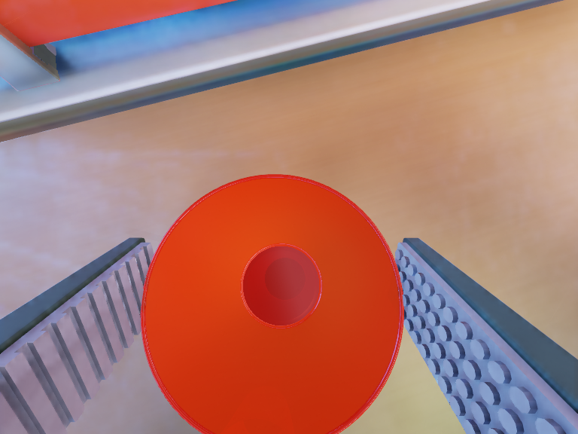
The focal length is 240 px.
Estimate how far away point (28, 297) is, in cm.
29.1
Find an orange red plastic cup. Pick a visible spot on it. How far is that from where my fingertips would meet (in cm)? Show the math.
Where the fingertips would meet: at (275, 257), depth ≈ 8.6 cm
Orange red plastic cup: at (320, 323), depth ≈ 12.3 cm
Ahead = object depth - fingertip depth = 12.3 - 8.6 = 3.7 cm
Right of the fingertips ≈ 2.1 cm
Down from the fingertips ≈ 4.1 cm
Total distance = √(ahead² + right² + down²) = √(3.7² + 2.1² + 4.1²) = 5.9 cm
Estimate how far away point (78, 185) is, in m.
0.325
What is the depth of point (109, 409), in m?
0.263
